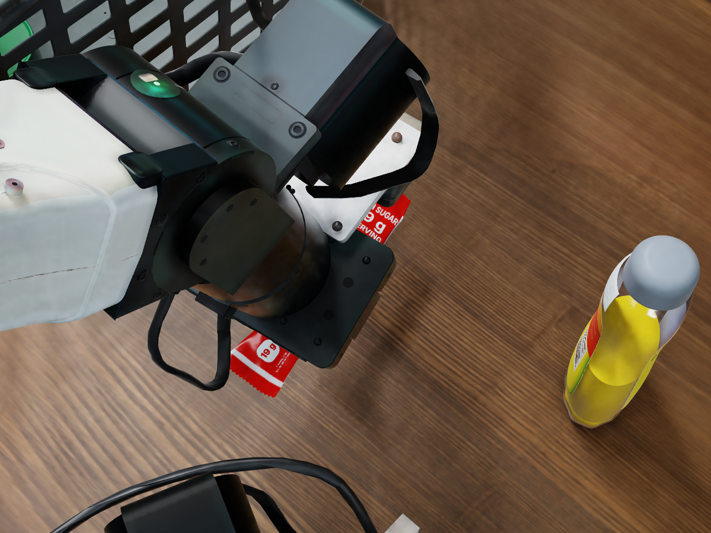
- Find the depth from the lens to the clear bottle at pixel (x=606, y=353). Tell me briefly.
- Looks like 582 mm.
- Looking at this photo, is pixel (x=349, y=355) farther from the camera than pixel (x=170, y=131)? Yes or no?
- Yes
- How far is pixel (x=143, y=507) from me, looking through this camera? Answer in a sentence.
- It's roughly 393 mm from the lens.
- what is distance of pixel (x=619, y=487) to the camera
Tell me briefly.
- 643 mm or so.
